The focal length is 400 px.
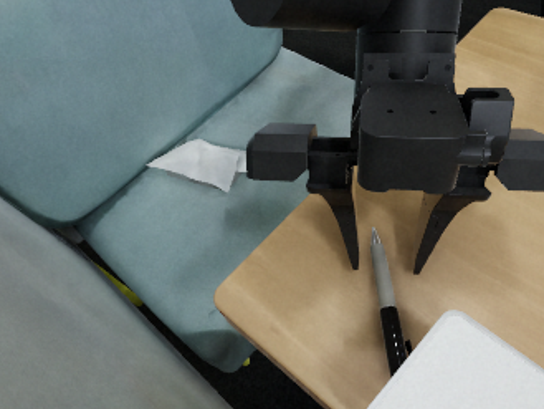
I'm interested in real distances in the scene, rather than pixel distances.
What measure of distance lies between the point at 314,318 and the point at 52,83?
0.565 m

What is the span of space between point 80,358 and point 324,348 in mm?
182

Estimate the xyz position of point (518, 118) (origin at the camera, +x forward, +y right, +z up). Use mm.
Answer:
(362, 233, 80)

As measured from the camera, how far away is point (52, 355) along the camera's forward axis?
0.270m

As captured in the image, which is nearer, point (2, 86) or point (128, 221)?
point (2, 86)

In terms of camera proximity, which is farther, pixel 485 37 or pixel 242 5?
pixel 485 37

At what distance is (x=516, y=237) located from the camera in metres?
0.292

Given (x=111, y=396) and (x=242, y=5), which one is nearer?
(x=242, y=5)

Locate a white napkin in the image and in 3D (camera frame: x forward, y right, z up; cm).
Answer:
[227, 161], at (76.1, -7.8, 7.8)

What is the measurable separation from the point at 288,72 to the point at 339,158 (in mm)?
713

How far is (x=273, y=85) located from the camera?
35.03 inches

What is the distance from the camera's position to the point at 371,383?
25.2cm

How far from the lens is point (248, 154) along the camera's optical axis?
0.820ft

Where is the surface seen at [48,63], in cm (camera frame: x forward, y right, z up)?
(62.3, -32.1, 20.3)

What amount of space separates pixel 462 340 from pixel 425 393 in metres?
0.031

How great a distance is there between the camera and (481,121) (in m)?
0.173

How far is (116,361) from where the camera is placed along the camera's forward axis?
1.220 feet

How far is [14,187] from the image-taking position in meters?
0.671
